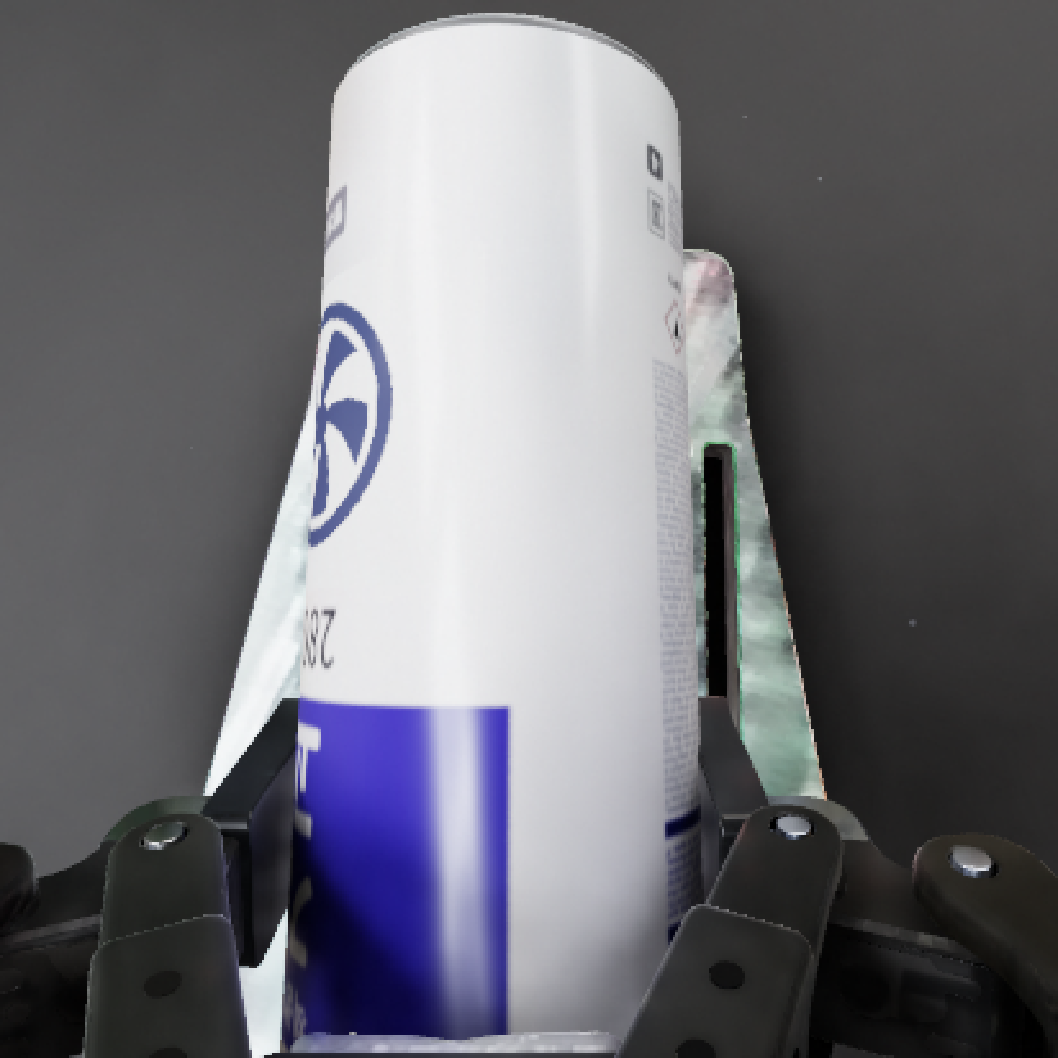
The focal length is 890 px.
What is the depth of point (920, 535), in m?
0.282
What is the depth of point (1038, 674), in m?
0.273
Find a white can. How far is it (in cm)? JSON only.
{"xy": [445, 291], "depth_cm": 12.2}
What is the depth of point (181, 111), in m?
0.314
